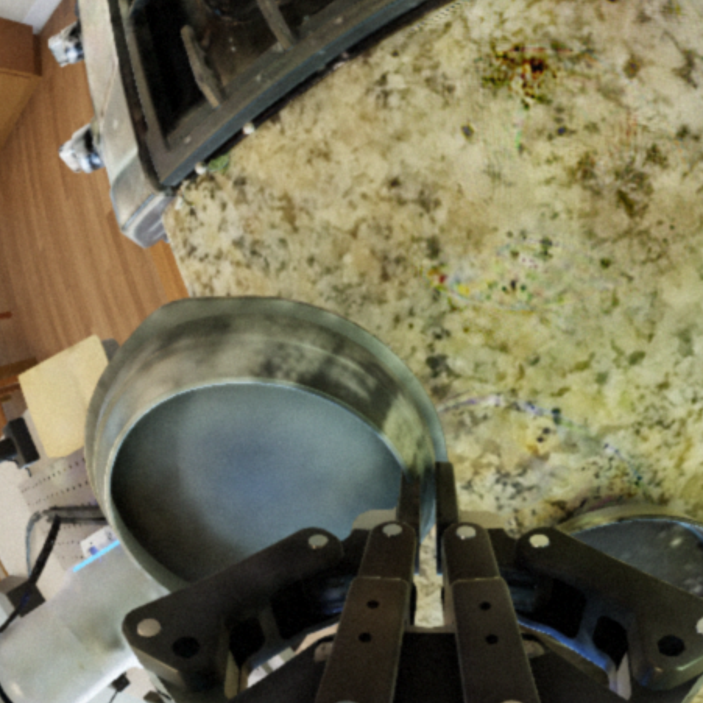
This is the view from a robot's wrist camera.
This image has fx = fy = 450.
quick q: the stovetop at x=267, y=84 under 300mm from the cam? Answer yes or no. yes
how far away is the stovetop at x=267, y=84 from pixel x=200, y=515 They're about 222mm apart.
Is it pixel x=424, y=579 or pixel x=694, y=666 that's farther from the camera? That's pixel x=424, y=579.
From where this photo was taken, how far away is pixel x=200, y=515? Its depth is about 152mm.
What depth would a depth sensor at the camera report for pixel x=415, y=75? I'd say 206mm.
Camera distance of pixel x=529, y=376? Roughly 221mm.
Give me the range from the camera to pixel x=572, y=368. Maybe 210mm.
